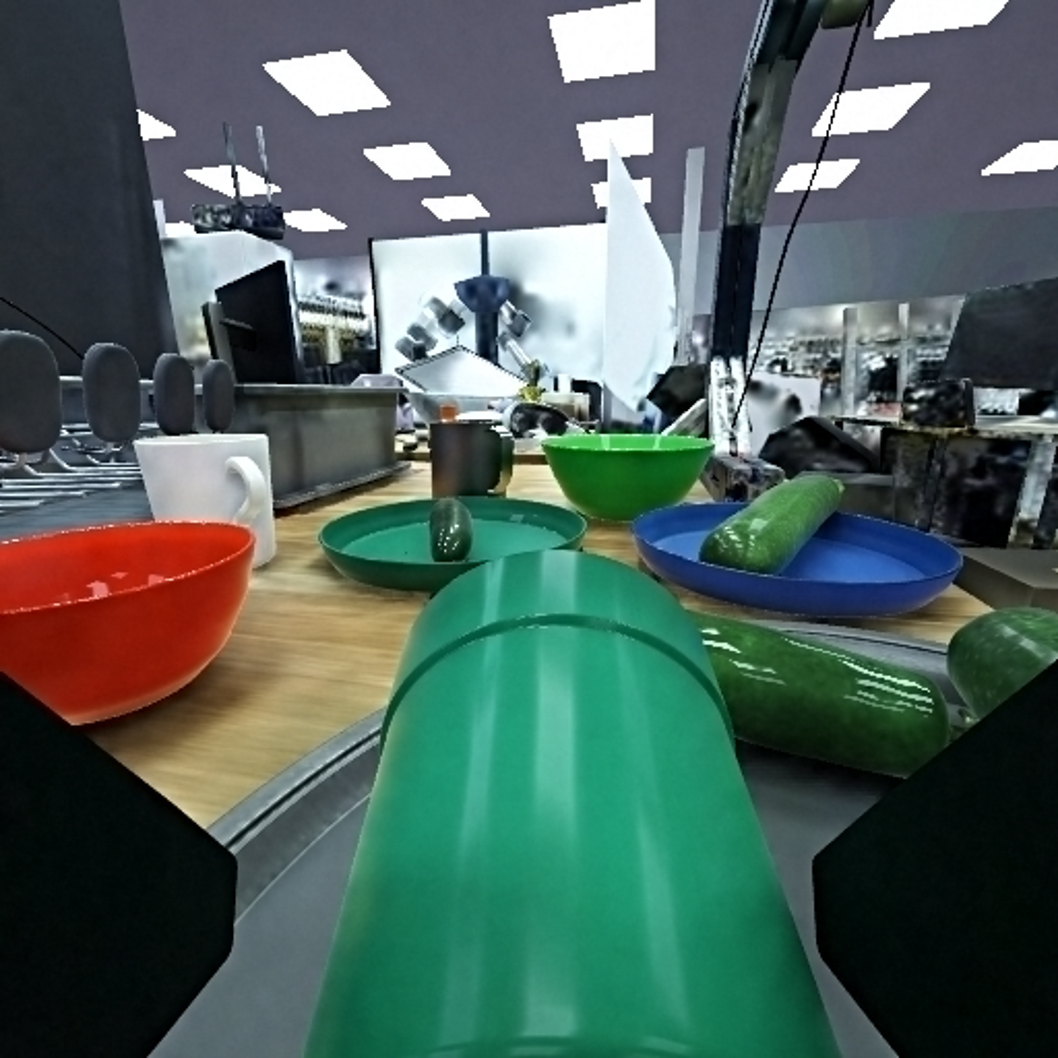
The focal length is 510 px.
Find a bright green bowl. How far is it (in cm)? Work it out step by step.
Pixel: (585, 478)
Endpoints: (556, 478), (697, 478)
Apparent size = 697 - 556 = 141 px
Physical size ~ 12.0 cm
Depth = focal length * physical size / apparent size = 510 * 12.0 / 141 = 43.4 cm
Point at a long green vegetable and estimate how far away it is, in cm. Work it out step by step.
Pixel: (755, 532)
Endpoints: (752, 503), (799, 550)
Apparent size = sqrt((799 - 752)**2 + (550 - 503)**2) = 66 px
Physical size ~ 3.8 cm
Depth = focal length * physical size / apparent size = 510 * 3.8 / 66 = 29.4 cm
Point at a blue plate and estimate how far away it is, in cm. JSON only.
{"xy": [852, 563], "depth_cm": 33.4}
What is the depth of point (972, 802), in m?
0.043
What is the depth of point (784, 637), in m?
0.156
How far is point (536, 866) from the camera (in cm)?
5.2
